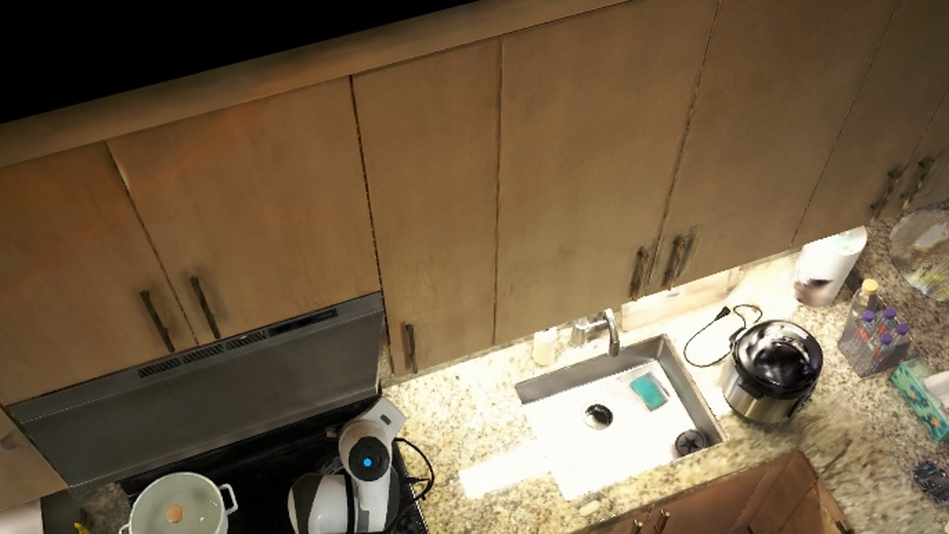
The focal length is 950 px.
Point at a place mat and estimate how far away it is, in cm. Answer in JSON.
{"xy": [930, 278], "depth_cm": 294.9}
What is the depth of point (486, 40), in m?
1.537
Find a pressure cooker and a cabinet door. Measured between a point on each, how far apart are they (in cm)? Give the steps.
Pressure cooker: pixel (771, 352), depth ≈ 268.1 cm
Cabinet door: pixel (596, 75), depth ≈ 169.2 cm
Gap in the image plane ≈ 89.4 cm
Depth gap = 268.1 - 169.2 = 98.9 cm
Total distance = sqrt(gap in the image plane^2 + depth gap^2) = sqrt(89.4^2 + 98.9^2) = 133.3 cm
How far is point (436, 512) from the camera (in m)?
2.682
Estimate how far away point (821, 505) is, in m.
2.829
